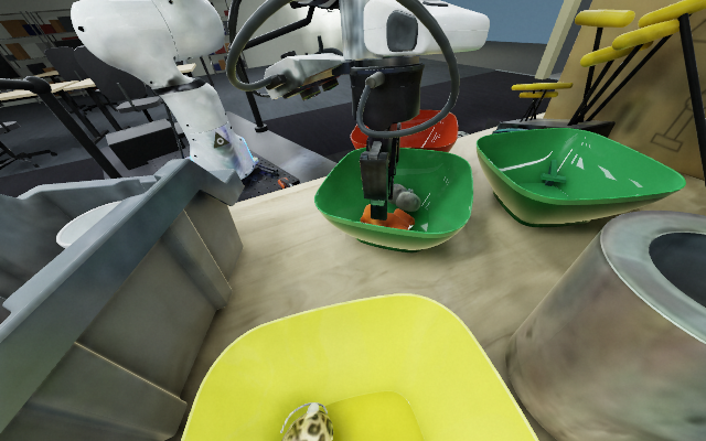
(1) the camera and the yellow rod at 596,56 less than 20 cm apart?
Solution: no
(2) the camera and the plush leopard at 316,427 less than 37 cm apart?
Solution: yes
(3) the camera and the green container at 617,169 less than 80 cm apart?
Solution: yes
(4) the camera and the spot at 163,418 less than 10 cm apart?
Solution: no
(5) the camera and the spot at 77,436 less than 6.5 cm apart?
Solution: no
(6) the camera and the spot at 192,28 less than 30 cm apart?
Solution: no
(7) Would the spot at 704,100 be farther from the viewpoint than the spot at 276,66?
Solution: yes
